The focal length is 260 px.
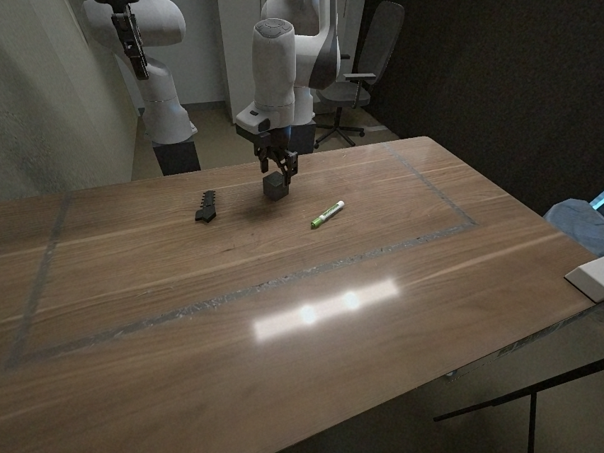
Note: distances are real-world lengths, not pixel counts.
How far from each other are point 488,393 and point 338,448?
73.7 cm

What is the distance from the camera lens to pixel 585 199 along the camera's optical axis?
157.3 cm

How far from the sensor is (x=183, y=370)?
1.397ft

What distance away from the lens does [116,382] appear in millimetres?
406

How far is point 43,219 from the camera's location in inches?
24.70

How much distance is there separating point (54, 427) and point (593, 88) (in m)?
2.412

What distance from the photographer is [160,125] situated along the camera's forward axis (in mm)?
868

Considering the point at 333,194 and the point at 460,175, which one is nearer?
the point at 333,194

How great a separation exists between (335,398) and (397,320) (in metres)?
0.189

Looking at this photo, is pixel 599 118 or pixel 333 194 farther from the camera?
pixel 599 118

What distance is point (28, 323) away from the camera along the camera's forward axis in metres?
0.456

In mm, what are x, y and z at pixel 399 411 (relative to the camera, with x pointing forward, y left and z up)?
(1137, -416, -801)

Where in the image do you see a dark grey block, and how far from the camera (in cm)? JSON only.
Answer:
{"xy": [269, 182], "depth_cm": 70.2}

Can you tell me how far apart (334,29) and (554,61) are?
182.4cm

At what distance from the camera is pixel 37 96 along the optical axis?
3.425 ft

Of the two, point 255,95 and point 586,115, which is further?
point 586,115

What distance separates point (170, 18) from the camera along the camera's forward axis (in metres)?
0.702

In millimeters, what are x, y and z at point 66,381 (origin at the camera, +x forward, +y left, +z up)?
(401, 379, -249)

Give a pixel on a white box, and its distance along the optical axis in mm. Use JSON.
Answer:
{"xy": [593, 285], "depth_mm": 571}
